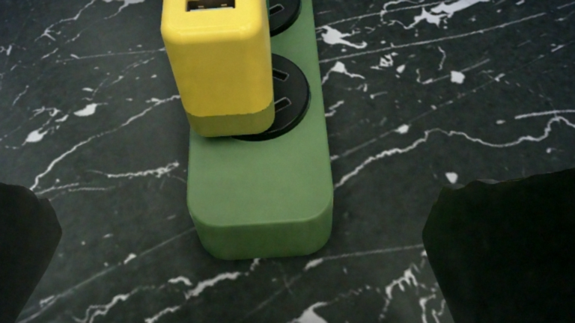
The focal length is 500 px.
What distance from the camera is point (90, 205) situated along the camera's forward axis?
185 millimetres

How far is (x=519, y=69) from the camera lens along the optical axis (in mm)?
212

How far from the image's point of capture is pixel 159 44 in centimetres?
22.5

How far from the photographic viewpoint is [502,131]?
19.7cm

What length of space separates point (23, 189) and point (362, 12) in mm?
180

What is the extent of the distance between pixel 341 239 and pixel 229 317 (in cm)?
4.6

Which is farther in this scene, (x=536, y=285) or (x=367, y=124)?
(x=367, y=124)

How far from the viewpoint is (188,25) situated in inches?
4.84

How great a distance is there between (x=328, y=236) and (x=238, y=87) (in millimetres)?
64

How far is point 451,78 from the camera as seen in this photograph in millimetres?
210

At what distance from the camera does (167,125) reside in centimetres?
20.2

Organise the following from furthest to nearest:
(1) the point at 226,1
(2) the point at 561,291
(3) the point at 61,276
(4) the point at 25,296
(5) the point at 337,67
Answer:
1. (5) the point at 337,67
2. (3) the point at 61,276
3. (1) the point at 226,1
4. (4) the point at 25,296
5. (2) the point at 561,291

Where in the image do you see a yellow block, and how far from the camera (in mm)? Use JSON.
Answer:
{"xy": [233, 89], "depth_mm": 139}

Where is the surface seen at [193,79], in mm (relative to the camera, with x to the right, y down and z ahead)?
(-25, -22, 134)

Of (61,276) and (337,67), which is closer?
(61,276)

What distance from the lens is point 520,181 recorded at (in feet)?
0.219

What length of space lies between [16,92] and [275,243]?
0.439ft

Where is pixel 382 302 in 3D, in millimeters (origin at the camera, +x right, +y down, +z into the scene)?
(31, 46, 164)
